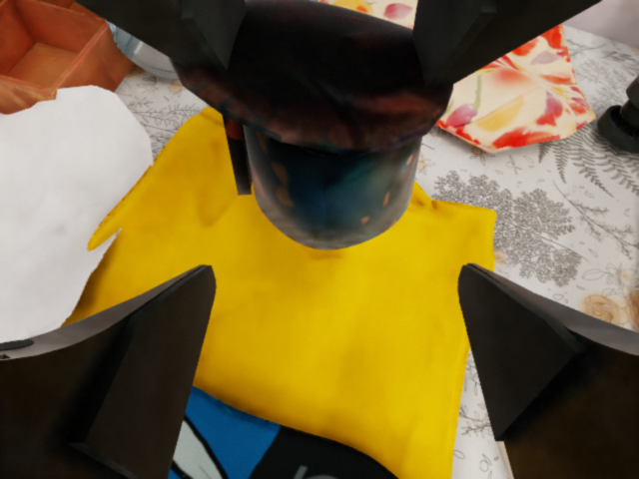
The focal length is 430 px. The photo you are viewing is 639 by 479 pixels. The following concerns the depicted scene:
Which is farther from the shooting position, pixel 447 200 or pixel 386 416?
pixel 447 200

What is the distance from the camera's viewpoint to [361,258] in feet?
1.006

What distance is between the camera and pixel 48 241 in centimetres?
27.6

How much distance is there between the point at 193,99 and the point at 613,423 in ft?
1.253

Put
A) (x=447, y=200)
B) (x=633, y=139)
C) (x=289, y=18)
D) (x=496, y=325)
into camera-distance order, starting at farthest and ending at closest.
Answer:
(x=633, y=139), (x=447, y=200), (x=289, y=18), (x=496, y=325)

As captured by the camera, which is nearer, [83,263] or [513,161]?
[83,263]

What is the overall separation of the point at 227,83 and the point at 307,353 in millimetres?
194

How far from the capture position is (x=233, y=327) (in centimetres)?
27.6

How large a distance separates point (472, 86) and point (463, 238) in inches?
5.85

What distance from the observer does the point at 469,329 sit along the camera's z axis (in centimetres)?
14.1

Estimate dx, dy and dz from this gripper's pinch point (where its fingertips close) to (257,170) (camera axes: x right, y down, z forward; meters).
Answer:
(-0.026, -0.033, 0.010)

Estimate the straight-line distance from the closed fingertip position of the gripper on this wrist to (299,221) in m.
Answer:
0.018

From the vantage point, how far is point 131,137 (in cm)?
30.2

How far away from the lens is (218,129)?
0.338m

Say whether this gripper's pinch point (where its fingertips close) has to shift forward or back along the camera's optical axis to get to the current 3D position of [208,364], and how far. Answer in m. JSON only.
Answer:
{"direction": "forward", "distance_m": 0.115}

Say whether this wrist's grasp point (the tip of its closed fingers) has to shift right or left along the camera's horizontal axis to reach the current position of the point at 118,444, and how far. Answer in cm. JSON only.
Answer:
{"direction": "left", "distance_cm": 4.7}

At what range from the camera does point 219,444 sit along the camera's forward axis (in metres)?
0.228

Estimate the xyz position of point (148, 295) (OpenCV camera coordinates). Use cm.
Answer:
(-4.6, 1.5, 11.4)

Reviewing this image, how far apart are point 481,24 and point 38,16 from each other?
1.327ft

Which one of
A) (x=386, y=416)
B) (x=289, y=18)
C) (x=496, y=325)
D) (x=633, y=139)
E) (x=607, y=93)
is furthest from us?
(x=607, y=93)

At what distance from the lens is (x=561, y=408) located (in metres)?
0.091

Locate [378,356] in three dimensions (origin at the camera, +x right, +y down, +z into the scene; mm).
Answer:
(38, 76, 275)

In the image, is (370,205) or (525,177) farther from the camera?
(525,177)

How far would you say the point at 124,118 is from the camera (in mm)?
298

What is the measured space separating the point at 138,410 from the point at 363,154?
91 millimetres

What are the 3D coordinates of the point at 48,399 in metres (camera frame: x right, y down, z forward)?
(-0.048, 0.028, 0.075)

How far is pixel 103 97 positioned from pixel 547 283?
1.172 feet
